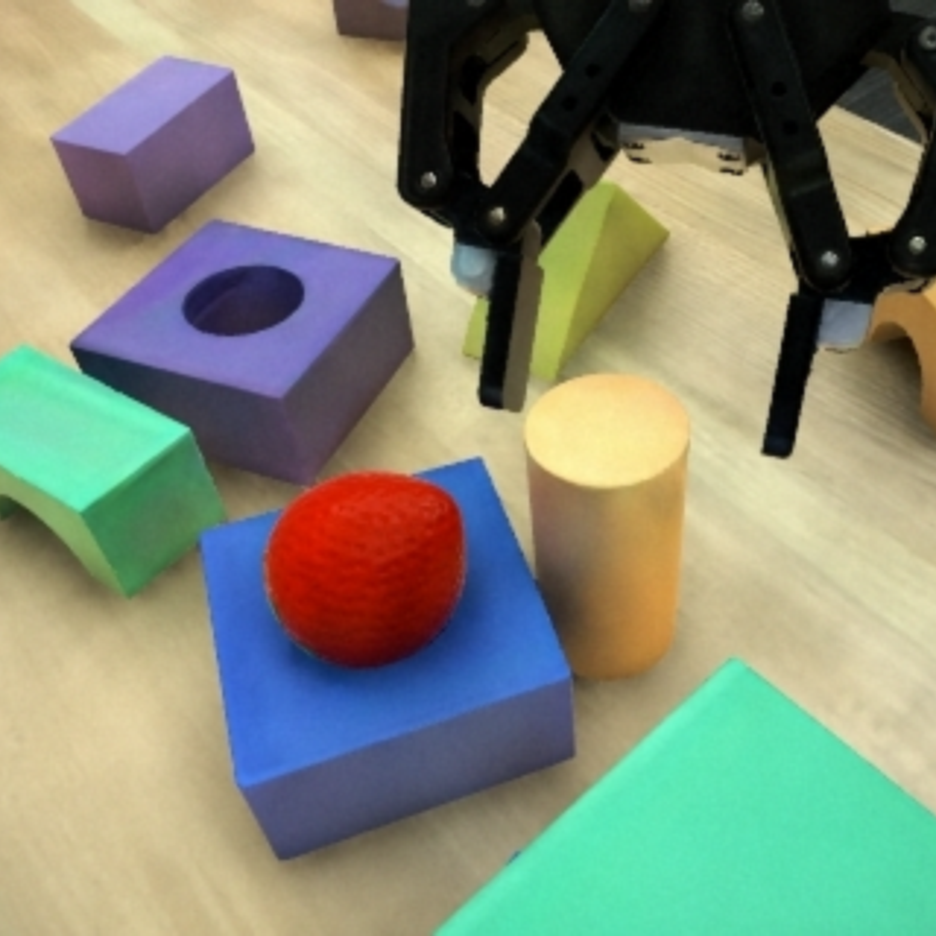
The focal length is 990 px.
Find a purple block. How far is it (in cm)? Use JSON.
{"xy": [261, 311], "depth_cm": 34.7}
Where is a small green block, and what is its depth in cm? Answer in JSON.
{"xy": [106, 457], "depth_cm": 27.0}
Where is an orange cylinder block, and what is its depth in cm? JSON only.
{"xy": [621, 554], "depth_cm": 23.0}
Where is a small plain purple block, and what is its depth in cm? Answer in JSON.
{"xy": [147, 162], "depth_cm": 39.8}
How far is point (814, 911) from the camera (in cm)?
15.4
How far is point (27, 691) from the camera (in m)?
0.265
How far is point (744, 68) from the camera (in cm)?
21.9
